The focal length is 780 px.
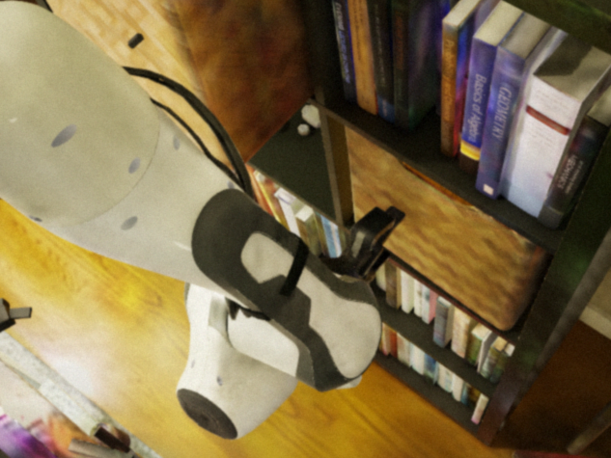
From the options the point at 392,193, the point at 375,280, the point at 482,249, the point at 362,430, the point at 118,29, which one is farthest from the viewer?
the point at 362,430

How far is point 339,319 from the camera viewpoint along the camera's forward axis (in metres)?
0.62

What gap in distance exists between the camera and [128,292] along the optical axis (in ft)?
6.95

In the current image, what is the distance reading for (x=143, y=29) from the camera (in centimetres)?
77.9

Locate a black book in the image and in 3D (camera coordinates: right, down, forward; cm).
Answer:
[374,5], at (6.9, -22.6, 78.9)

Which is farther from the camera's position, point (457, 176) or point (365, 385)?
point (365, 385)

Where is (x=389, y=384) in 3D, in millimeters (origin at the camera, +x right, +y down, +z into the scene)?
(208, 384, 1933)

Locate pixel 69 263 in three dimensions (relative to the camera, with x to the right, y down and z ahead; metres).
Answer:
(-0.658, 0.097, 2.177)

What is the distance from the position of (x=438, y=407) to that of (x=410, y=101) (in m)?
1.13

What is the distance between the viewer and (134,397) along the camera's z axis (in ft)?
6.53

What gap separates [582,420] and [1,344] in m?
1.49

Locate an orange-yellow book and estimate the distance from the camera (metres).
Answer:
(365, 101), 0.971 metres

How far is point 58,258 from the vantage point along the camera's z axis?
86.11 inches

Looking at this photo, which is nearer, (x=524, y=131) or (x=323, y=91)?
(x=524, y=131)

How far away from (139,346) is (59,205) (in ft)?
5.42

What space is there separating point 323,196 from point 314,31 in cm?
50.1

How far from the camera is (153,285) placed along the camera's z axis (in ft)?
6.95

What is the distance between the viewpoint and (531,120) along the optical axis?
0.76 metres

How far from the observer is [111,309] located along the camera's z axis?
2.10 meters
